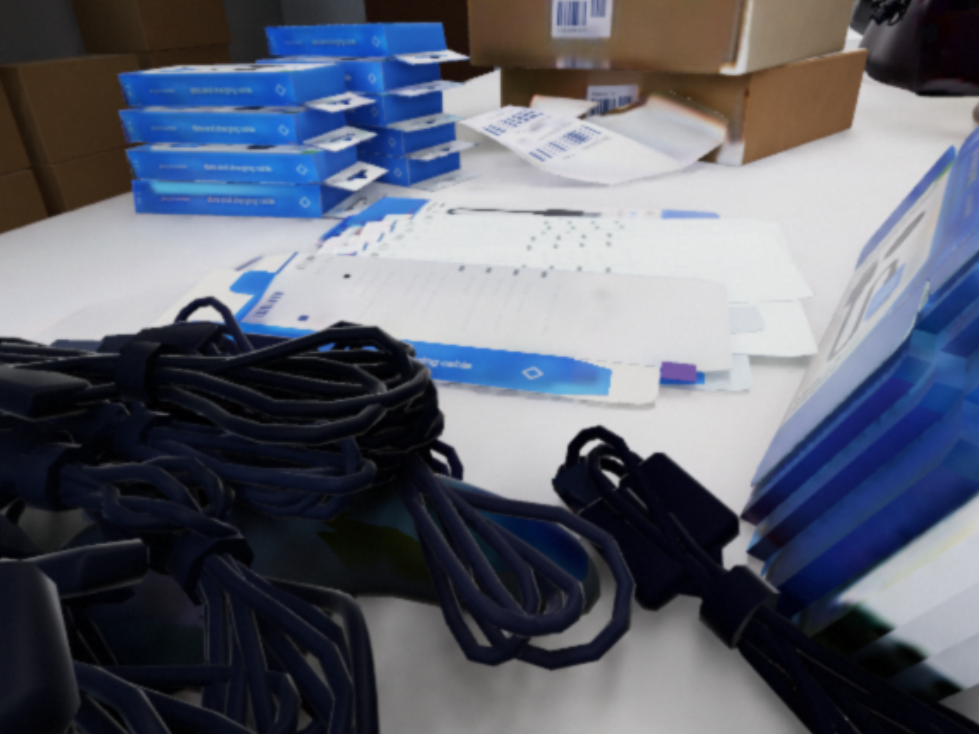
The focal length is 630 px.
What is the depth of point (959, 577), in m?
0.10
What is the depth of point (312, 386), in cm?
14.4
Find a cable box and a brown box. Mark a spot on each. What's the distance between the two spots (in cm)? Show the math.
Cable box: pixel (204, 165), depth ≈ 44.0 cm
Brown box: pixel (734, 6), depth ≈ 43.3 cm
Difference across the image ≈ 38.1 cm
Depth difference = 44.0 - 43.3 = 0.7 cm
Total distance = √(difference across the image² + depth difference²) = √(38.1² + 0.7²) = 38.1 cm
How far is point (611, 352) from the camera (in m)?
0.24
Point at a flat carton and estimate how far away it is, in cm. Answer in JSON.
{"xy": [779, 331], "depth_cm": 24.4}
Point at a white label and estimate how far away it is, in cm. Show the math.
Pixel: (566, 148)
Edges: (499, 141), (724, 135)
Size in the image = √((724 - 499)² + (141 - 135)²) = 225 px
Real size ≈ 18.0 cm
Distance from the camera = focal length × real size / size in the image = 630 × 18.0 / 225 = 50.4 cm
